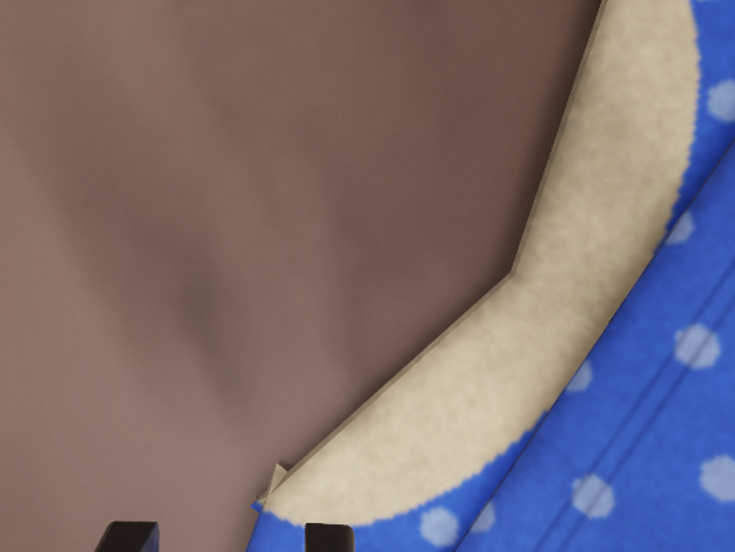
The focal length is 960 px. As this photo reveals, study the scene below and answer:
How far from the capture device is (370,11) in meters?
0.209

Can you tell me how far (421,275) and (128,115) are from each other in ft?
0.246

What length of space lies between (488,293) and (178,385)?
0.242ft

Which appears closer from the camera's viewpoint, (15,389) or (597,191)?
(597,191)

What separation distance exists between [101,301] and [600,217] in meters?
0.113

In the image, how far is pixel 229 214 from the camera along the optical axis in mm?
216

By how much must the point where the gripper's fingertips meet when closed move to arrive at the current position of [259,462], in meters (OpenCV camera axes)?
(-0.002, -0.008, 0.058)

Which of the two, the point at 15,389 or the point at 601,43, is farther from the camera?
the point at 15,389

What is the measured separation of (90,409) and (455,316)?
8.7cm

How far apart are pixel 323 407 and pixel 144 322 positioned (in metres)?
0.045

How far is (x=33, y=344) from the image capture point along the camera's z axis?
0.729 feet

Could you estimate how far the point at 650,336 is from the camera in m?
0.194

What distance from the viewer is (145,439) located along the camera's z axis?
0.728ft

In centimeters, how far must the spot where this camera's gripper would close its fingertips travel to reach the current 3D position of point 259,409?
6.1

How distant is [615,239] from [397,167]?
0.049 meters

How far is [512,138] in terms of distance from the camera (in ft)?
0.684

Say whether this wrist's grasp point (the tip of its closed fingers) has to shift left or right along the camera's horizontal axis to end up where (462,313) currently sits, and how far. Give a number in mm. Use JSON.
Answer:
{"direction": "right", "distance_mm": 44}

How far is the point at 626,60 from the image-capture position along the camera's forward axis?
20.0cm

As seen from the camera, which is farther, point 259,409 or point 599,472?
point 259,409

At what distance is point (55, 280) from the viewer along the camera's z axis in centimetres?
22.0

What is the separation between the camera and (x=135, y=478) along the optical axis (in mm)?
223

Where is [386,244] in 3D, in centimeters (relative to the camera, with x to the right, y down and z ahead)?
(0.4, -0.7, 21.3)

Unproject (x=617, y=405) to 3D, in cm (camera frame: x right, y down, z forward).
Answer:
(5.0, 2.6, 19.4)

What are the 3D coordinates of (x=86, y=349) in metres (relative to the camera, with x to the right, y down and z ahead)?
(-0.065, 0.017, 0.221)
